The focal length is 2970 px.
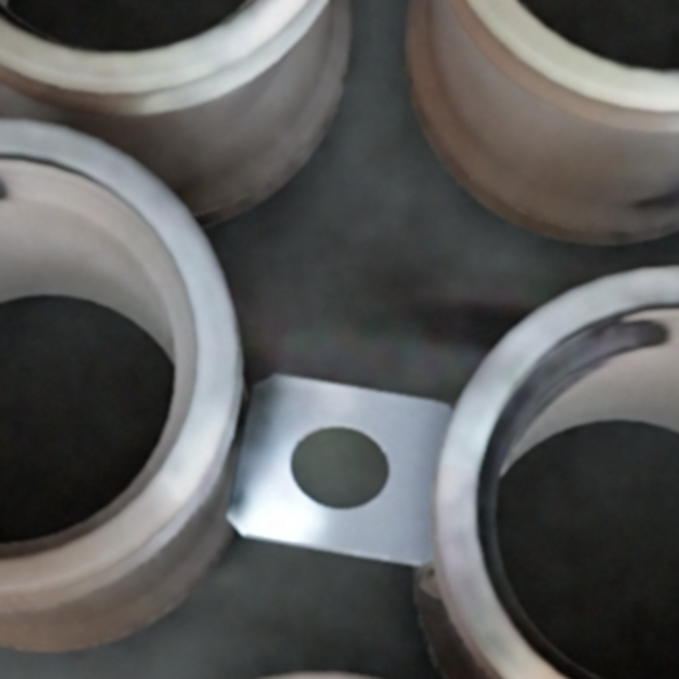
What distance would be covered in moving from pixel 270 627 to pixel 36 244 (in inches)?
2.83

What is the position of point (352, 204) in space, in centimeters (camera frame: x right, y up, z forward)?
(0.2, 2.0, 43.5)

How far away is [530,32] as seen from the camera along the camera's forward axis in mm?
355

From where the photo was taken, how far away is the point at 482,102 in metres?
0.400

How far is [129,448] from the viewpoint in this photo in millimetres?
429

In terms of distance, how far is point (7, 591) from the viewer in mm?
341

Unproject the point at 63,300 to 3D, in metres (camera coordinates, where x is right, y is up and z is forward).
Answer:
(-0.040, 0.006, 0.432)

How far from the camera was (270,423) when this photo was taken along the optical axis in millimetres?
363

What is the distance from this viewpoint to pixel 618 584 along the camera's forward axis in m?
0.426

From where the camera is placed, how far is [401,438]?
362 millimetres

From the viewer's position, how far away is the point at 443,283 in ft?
1.422

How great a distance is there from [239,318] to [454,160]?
1.53 inches

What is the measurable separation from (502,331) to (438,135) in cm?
3.1

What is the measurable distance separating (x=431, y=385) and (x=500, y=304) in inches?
0.61

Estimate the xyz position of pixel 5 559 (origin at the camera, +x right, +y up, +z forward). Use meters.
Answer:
(-0.038, -0.025, 0.342)

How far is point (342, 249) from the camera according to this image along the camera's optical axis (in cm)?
43.4

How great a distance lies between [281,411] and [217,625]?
0.070 m

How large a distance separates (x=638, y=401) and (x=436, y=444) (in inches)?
1.93
